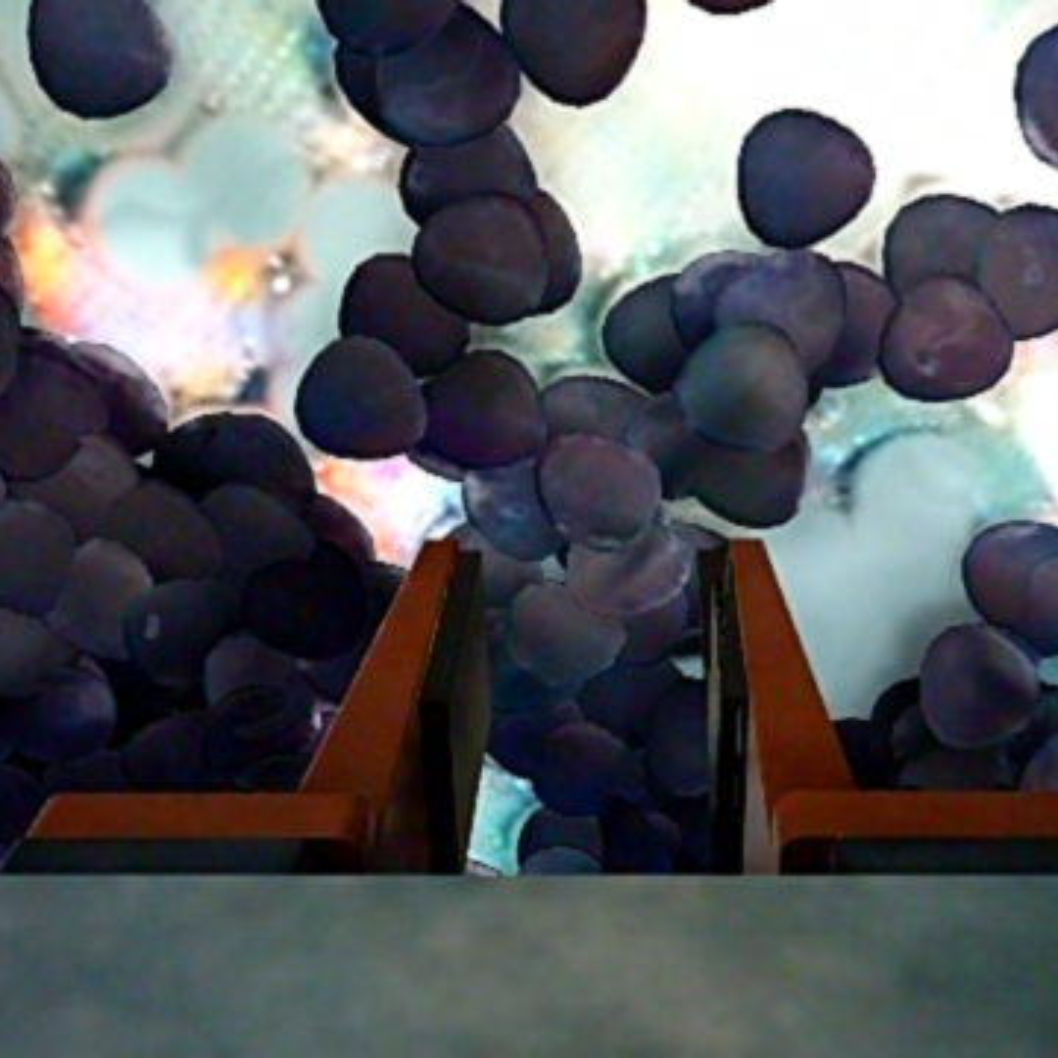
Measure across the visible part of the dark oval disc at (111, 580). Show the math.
Actual span ≈ 4.3 cm
Edges: (17, 701), (182, 490)
Apparent span = √((182 - 17)² + (701 - 490)²) = 268 px
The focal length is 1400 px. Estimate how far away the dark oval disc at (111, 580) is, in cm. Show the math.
Depth = focal length · actual span / apparent span = 1400 · 4.3 / 268 = 22.5 cm
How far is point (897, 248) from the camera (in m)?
0.20
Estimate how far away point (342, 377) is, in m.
0.21
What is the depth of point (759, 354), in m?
0.20
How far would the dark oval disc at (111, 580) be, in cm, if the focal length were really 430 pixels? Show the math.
Depth = focal length · actual span / apparent span = 430 · 4.3 / 268 = 6.9 cm
